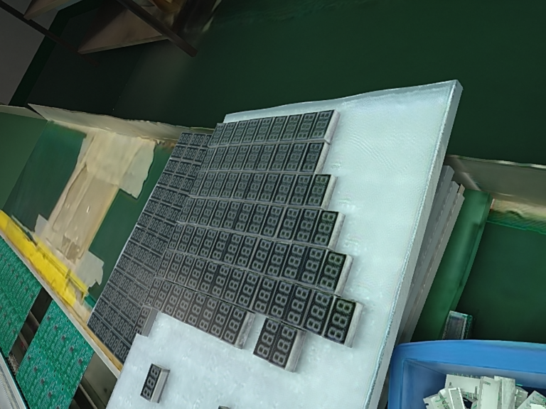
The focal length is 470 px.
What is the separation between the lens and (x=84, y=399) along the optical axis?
27.23 inches

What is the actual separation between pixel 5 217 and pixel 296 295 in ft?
3.15

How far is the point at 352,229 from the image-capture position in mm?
273

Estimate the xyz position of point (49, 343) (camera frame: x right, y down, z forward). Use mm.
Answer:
(-318, 198, 664)

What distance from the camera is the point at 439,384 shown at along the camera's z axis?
26.2 cm

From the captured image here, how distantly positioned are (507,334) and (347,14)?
165.9 cm

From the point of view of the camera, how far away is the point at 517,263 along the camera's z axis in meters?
0.28

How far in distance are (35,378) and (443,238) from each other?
608 millimetres

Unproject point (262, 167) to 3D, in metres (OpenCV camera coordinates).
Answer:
(-0.008, -0.027, 0.344)

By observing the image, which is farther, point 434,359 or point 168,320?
point 168,320

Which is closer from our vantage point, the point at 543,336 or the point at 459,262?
the point at 543,336

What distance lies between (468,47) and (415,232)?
123.7cm

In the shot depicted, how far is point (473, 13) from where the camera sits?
133.2 centimetres

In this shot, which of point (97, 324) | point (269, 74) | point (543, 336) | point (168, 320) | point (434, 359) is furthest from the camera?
point (269, 74)

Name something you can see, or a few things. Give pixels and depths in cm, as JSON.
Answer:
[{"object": "seven-segment display", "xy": [173, 297], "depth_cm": 35.3}, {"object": "green circuit board", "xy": [49, 373], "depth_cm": 62.9}]

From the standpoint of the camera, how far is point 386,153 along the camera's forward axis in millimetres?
278

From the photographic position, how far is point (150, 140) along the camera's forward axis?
0.69m

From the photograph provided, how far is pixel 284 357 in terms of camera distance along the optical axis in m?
0.26
